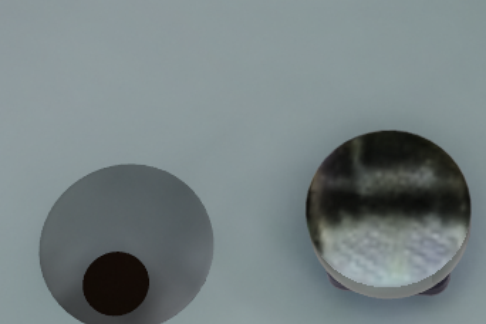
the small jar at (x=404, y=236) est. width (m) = 0.061
